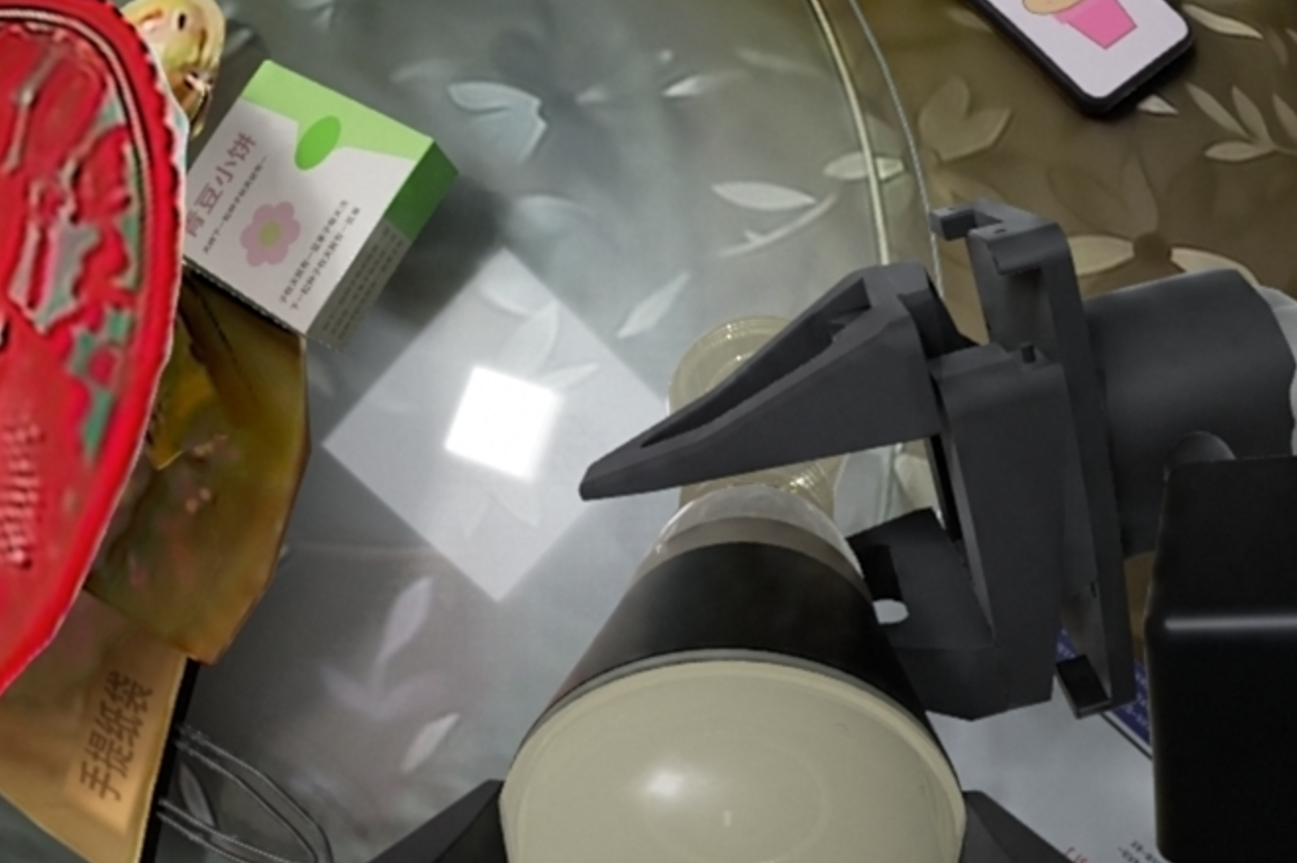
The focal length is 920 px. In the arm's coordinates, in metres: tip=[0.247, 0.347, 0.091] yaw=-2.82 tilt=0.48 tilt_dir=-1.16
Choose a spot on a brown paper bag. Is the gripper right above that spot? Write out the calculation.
Brown paper bag: at (140, 616)
Where the gripper would land: (734, 820)
Gap right in the picture ≈ -0.254 m
Gap up in the picture ≈ 0.008 m
Picture right, in the arm's axes = (cos(yaw), sin(yaw)) = (cos(-2.82), sin(-2.82)) = (-0.949, -0.316)
Picture up, in the arm's axes = (-sin(yaw), cos(yaw)) = (0.316, -0.949)
Move = gap right × picture right + gap up × picture up = -0.254 × (-0.949, -0.316) + 0.008 × (0.316, -0.949) = (0.244, 0.073) m
Goal = tip + move = (0.247, 0.347) + (0.244, 0.073) = (0.491, 0.420) m
Distance to move = √(0.244² + 0.073²) = 0.255 m
Lined up (within 0.02 m)? 0.255 ≥ 0.02, so no
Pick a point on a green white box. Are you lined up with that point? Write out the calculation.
Green white box: at (261, 183)
Where the gripper would land: (734, 820)
Gap right in the picture ≈ -0.200 m
Gap up in the picture ≈ 0.181 m
Picture right, in the arm's axes = (cos(yaw), sin(yaw)) = (cos(-2.82), sin(-2.82)) = (-0.949, -0.316)
Picture up, in the arm's axes = (-sin(yaw), cos(yaw)) = (0.316, -0.949)
Move = gap right × picture right + gap up × picture up = -0.200 × (-0.949, -0.316) + 0.181 × (0.316, -0.949) = (0.247, -0.109) m
Goal = tip + move = (0.247, 0.347) + (0.247, -0.109) = (0.494, 0.238) m
Distance to move = √(0.247² + (-0.109)²) = 0.270 m
Lined up (within 0.02 m)? 0.270 ≥ 0.02, so no
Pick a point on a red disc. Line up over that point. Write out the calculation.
Red disc: at (2, 477)
Where the gripper would land: (734, 820)
Gap right in the picture ≈ -0.253 m
Gap up in the picture ≈ 0.056 m
Picture right, in the arm's axes = (cos(yaw), sin(yaw)) = (cos(-2.82), sin(-2.82)) = (-0.949, -0.316)
Picture up, in the arm's axes = (-sin(yaw), cos(yaw)) = (0.316, -0.949)
Move = gap right × picture right + gap up × picture up = -0.253 × (-0.949, -0.316) + 0.056 × (0.316, -0.949) = (0.258, 0.027) m
Goal = tip + move = (0.247, 0.347) + (0.258, 0.027) = (0.505, 0.374) m
Distance to move = √(0.258² + 0.027²) = 0.259 m
Lined up to begin with (within 0.02 m)? 0.259 ≥ 0.02, so no
